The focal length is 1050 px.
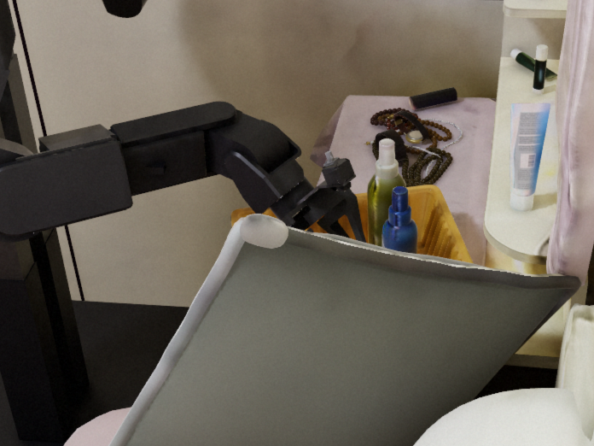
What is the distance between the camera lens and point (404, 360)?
3.402ft

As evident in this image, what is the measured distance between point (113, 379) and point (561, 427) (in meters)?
1.126

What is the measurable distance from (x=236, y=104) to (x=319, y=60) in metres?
0.192

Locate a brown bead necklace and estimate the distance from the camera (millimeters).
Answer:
(448,132), 1570 millimeters

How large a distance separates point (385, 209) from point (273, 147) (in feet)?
0.503

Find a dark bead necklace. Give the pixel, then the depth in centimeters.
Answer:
(428, 180), 147.5 centimeters

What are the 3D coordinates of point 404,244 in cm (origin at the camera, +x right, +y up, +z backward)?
(12.5, -2.5, -121.3)

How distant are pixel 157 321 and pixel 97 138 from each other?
0.895m

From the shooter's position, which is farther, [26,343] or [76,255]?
[76,255]

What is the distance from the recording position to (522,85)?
4.931 ft

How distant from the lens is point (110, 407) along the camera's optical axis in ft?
6.018

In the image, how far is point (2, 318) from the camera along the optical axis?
161.9 cm

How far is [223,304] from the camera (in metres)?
0.961

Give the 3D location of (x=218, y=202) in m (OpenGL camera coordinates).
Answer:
(-0.158, 0.041, -2.123)

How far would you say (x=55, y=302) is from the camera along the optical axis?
171.2cm

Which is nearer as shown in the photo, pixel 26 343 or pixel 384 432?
pixel 384 432

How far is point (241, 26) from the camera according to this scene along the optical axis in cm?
188.4

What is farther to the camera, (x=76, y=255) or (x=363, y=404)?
(x=76, y=255)

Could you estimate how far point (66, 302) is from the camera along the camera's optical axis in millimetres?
1747
